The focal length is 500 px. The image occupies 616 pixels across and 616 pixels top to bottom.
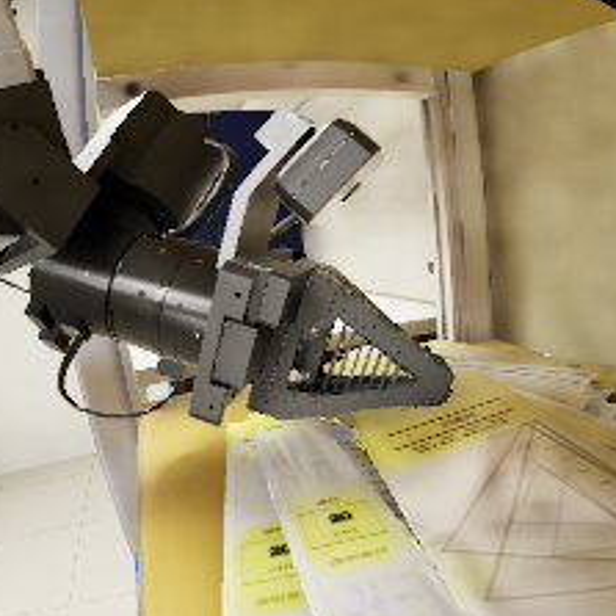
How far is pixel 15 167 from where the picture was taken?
0.557ft

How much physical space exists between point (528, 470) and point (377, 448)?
68mm

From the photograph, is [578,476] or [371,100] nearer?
[578,476]

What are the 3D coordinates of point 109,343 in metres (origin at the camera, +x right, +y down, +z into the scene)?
(-0.140, 0.021, 0.331)

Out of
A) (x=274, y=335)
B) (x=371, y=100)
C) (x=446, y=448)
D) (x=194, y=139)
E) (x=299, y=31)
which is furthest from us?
(x=371, y=100)

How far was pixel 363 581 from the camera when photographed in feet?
0.384

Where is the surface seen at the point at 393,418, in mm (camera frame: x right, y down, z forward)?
(39, 50, 219)

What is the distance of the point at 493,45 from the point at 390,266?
12.01 inches

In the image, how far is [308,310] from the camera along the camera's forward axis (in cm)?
20.0

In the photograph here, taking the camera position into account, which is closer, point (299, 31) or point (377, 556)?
point (377, 556)

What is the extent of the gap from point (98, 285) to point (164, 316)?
0.036 meters

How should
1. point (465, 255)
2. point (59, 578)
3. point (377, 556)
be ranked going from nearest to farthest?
point (377, 556)
point (465, 255)
point (59, 578)

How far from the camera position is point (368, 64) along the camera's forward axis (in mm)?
366

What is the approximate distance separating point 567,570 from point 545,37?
343mm

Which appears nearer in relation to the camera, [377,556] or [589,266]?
[377,556]

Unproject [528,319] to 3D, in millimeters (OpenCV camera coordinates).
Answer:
(193, 4, 406)

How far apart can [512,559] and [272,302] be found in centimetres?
11.6

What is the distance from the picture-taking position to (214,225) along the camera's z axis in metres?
0.724

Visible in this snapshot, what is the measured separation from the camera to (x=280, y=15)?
0.864 ft

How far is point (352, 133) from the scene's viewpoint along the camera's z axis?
0.179 meters

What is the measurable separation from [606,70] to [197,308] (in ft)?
1.031

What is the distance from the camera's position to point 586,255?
0.332 meters

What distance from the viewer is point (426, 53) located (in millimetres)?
347
